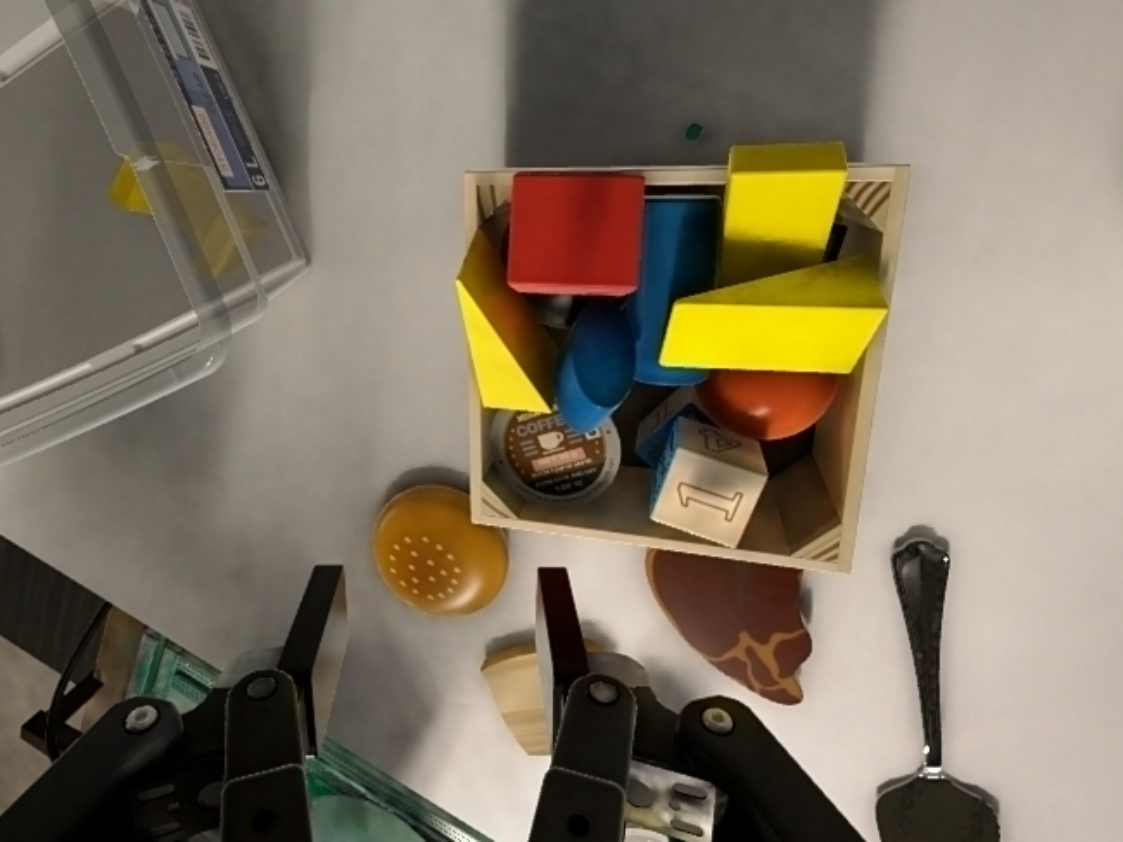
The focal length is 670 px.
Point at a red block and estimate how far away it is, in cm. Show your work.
Pixel: (550, 246)
Edge pixels: (509, 229), (640, 236)
Span in pixels = sqrt((640 - 509)^2 + (236 - 229)^2) = 131 px
Actual span ≈ 3.9 cm
Distance from the camera = focal length * actual span / span in pixels = 670 * 3.9 / 131 = 19.9 cm
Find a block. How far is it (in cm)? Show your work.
Pixel: (697, 483)
Edge pixels: (691, 533), (727, 430)
Span in pixels = sqrt((727 - 691)^2 + (533 - 430)^2) = 109 px
Actual span ≈ 4.0 cm
Distance from the camera = focal length * actual span / span in pixels = 670 * 4.0 / 109 = 24.6 cm
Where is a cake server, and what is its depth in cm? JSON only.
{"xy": [932, 820], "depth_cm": 29.9}
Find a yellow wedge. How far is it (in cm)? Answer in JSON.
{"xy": [762, 317], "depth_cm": 19.7}
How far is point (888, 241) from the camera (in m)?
0.194
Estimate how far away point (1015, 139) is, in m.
0.229
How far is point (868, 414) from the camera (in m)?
0.208
